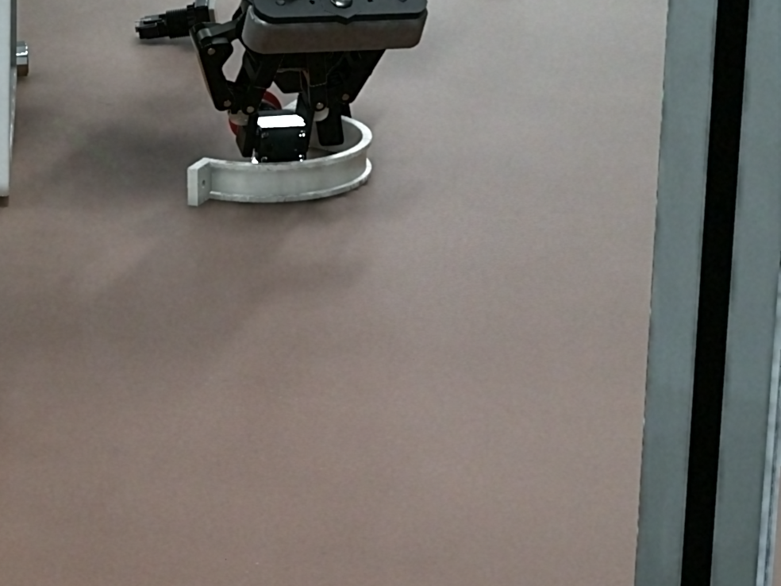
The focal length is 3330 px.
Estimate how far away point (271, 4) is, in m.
2.159
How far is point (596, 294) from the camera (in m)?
2.141
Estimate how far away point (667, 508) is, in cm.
106.1
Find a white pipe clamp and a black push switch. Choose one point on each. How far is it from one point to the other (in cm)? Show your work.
White pipe clamp: pixel (276, 183), depth ≈ 231.4 cm
Black push switch: pixel (167, 26), depth ≈ 271.5 cm
Gap in the image plane ≈ 18.2 cm
Depth gap = 271.5 - 231.4 = 40.1 cm
Distance = √(gap in the image plane² + depth gap²) = √(18.2² + 40.1²) = 44.0 cm
